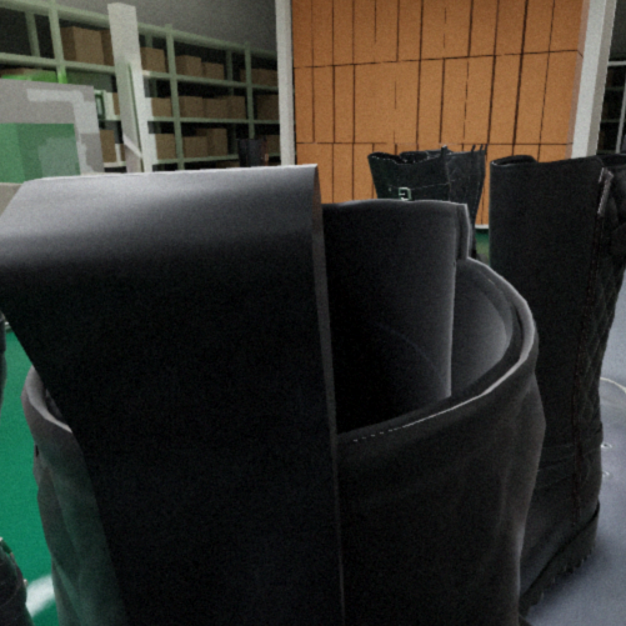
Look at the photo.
| the black boot at 278,549 distance from viewpoint | 2.7 centimetres |
| pixel 506,208 distance to camera | 35.4 centimetres |
| sensor-to-pixel 405,221 distance | 14.9 centimetres |
| pixel 554,452 camera range | 41.6 centimetres |
| pixel 459,425 depth | 3.3 centimetres |
| sensor-to-pixel 599,465 distance | 46.2 centimetres |
